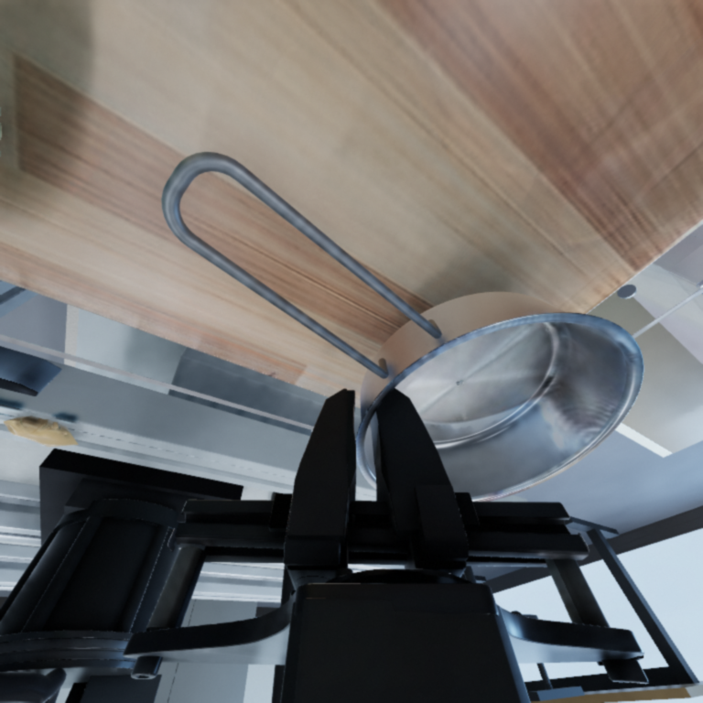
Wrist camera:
What is the distance between pixel <348, 470> and the silver metal pot at pixel <504, 436>, measured point to point?
A) 10 cm B) 17 cm

A

Check whether the distance from the camera to pixel <667, 136> is below 16 cm.
A) Yes B) No

A

How far away from the viewer does the silver metal pot at pixel <504, 436> sit?
A) 14 cm B) 45 cm C) 25 cm D) 80 cm

A

Estimate the true distance between pixel <53, 50> and pixel <278, 229>.
A) 7 cm B) 12 cm C) 20 cm D) 34 cm

A

If you measured straight from pixel <149, 596> to pixel <16, 171> with a ruler, what would you get?
A) 109 cm B) 52 cm C) 232 cm D) 24 cm

D

Who's closer to the camera, pixel <278, 229> or pixel <348, 470>?
A) pixel <278, 229> B) pixel <348, 470>

B

closest to cam between pixel <16, 171> and pixel <149, 596>?
A) pixel <149, 596> B) pixel <16, 171>

B

